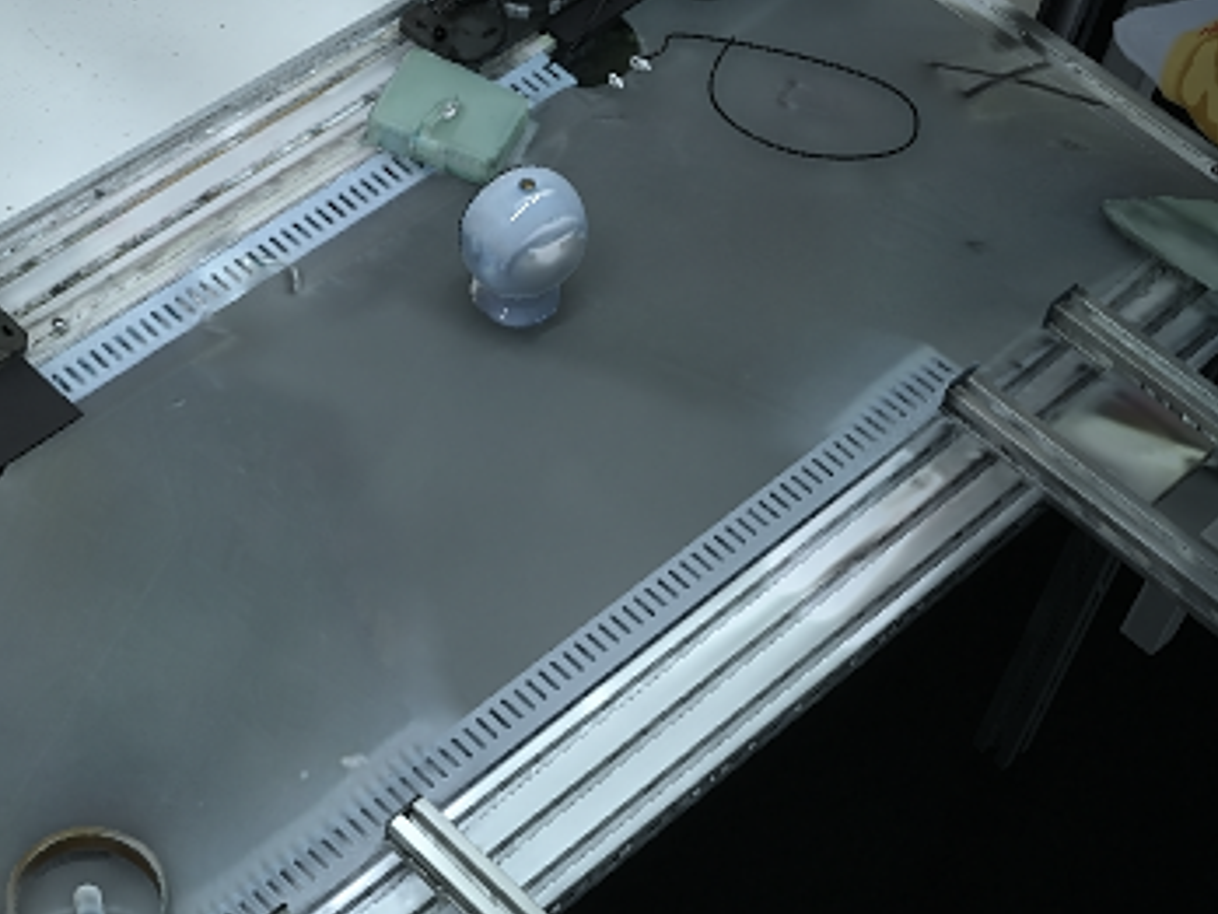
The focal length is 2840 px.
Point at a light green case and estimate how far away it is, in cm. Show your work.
Pixel: (474, 141)
Opposite edges: (381, 89), (513, 148)
Apparent size = √((513 - 381)² + (148 - 89)²) = 145 px
Physical size ≈ 10.6 cm
Distance from the camera = focal length × physical size / apparent size = 2840 × 10.6 / 145 = 207.6 cm
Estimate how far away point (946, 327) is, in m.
1.996
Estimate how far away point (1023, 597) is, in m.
2.802
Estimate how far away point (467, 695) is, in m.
1.785
